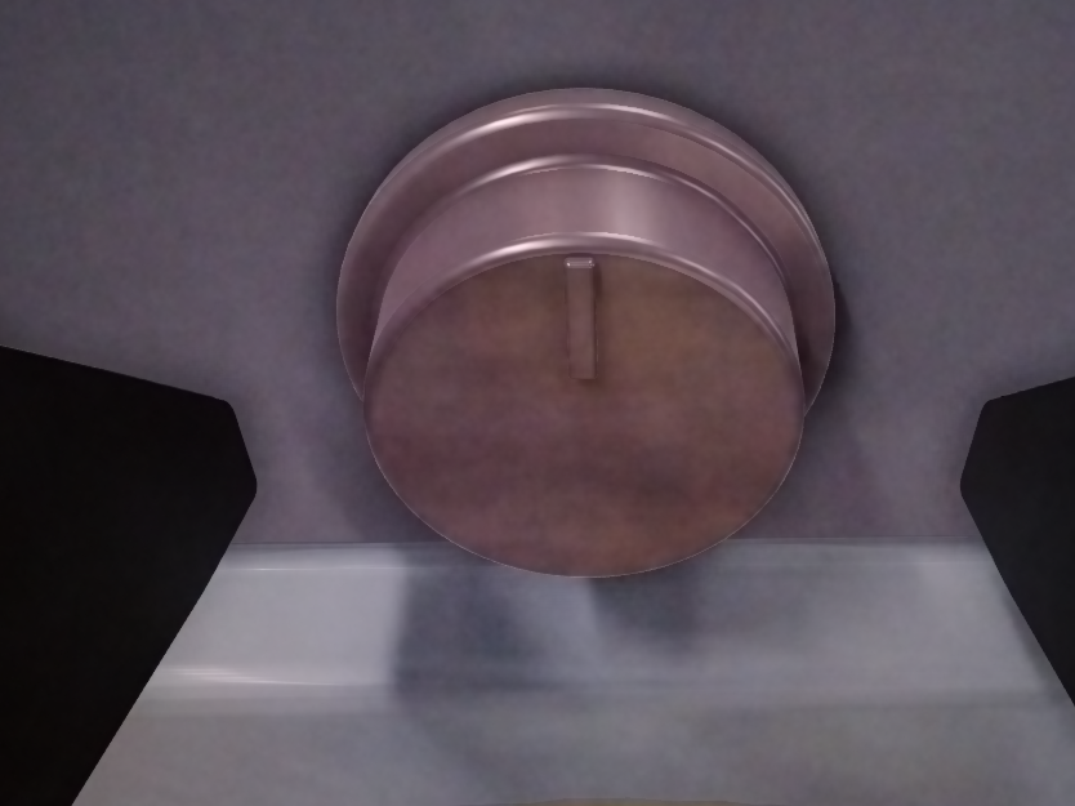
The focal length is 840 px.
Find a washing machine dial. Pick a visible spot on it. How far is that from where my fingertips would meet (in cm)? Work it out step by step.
Where the fingertips would meet: pixel (607, 442), depth ~ 8.6 cm
Washing machine dial: pixel (647, 267), depth ~ 6.3 cm
Forward = object depth - fingertip depth = 6.3 - 8.6 = -2.3 cm
Right of the fingertips ~ 0.3 cm
Down from the fingertips ~ -1.5 cm
Distance = sqrt(forward**2 + right**2 + down**2) = sqrt((-2.3)**2 + 0.3**2 + (-1.5)**2) = 2.8 cm
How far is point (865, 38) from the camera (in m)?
0.07
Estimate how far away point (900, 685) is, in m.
0.11
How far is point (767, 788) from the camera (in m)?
0.12
